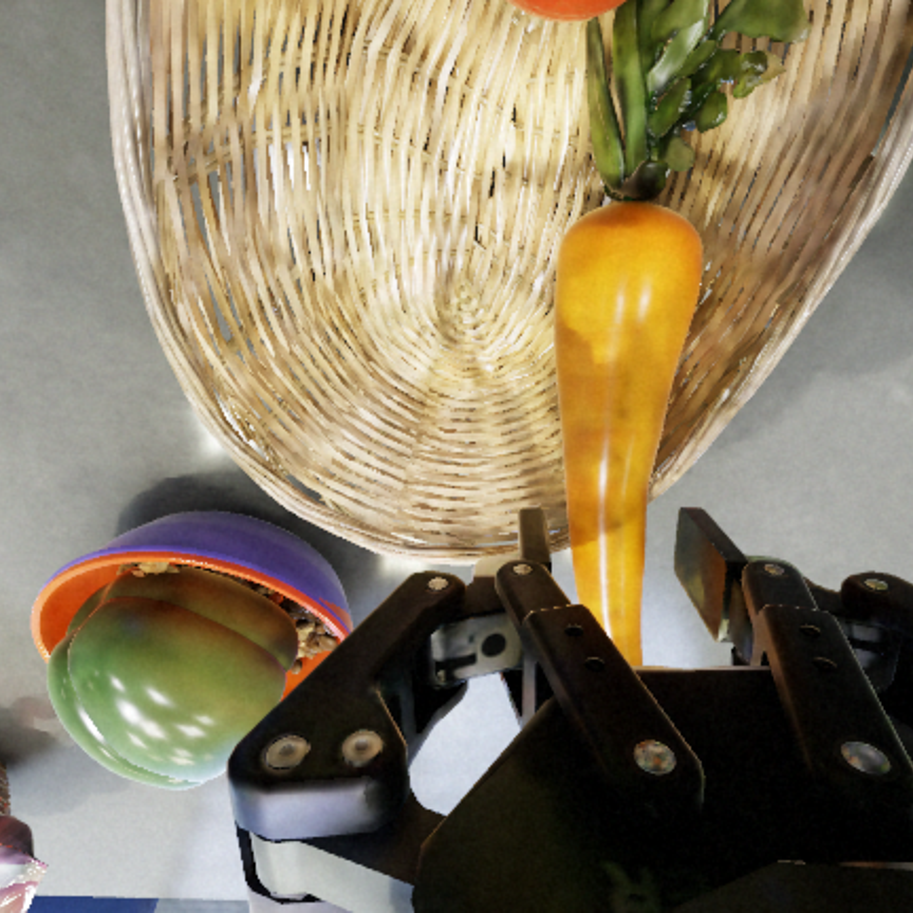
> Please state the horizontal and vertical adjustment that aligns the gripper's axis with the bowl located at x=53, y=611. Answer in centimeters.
Left by 22.1 cm / down by 5.9 cm
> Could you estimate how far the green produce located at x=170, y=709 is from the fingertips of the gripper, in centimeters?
16.9 cm
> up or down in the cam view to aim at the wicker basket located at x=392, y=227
Up
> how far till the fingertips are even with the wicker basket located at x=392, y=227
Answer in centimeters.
3.2 cm
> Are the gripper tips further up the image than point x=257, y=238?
No
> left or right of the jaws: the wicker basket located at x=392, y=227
Left
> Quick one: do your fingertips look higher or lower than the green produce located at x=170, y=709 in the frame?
Higher
